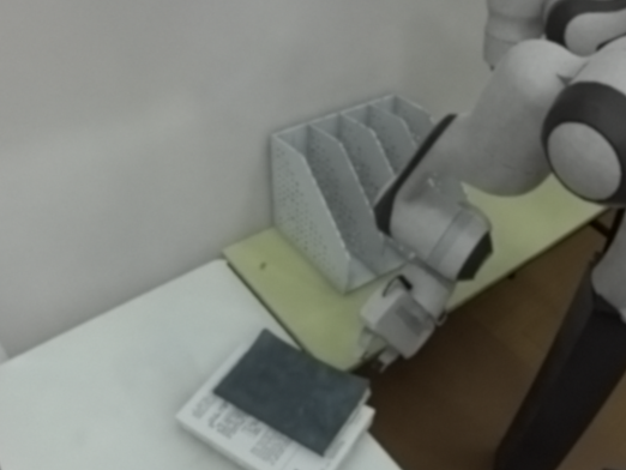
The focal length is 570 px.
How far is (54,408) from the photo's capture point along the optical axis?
0.91m

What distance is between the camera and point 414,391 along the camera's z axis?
177.3cm

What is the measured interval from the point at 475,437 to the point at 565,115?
57.31 inches

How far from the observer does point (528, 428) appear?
4.197 ft

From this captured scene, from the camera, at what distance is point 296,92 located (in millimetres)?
1105

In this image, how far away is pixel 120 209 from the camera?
1000mm

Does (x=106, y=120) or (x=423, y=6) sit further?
(x=423, y=6)

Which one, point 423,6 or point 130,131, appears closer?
point 130,131

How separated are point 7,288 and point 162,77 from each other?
47.4cm

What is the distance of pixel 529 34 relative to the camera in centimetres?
77.0

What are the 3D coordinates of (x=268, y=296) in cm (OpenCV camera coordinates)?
(-8.7, 11.9, 109.8)

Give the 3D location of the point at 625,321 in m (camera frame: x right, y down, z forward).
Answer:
(0.594, 0.144, 0.964)

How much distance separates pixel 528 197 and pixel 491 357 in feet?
2.35

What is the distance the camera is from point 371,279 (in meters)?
1.13

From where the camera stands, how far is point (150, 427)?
0.89 meters

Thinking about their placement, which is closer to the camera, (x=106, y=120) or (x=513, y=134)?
(x=513, y=134)

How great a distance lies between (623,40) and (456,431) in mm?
1445
